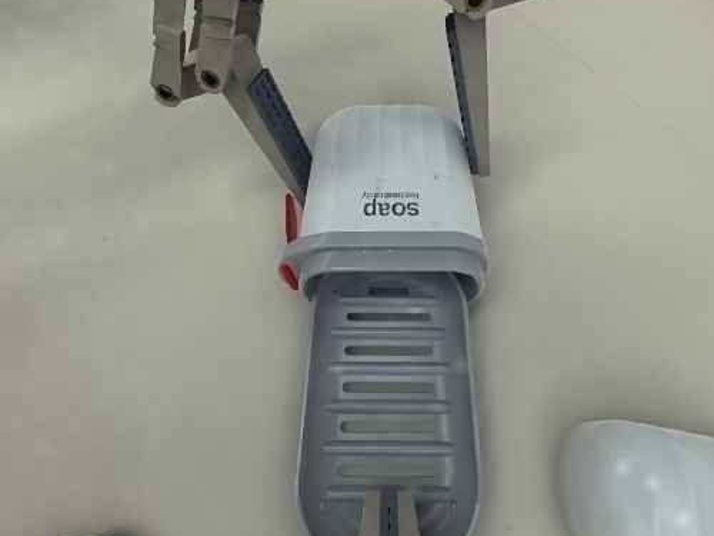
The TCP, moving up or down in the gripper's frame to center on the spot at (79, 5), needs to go 0.198 m up.
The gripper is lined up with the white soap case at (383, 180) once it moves 0.002 m left and 0.090 m up.
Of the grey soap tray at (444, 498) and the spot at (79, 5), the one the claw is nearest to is the grey soap tray at (444, 498).
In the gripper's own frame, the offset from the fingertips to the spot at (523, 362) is 0.051 m right, 0.023 m up and 0.045 m forward.
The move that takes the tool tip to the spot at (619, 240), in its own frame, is 0.104 m right, 0.060 m up and 0.082 m forward.
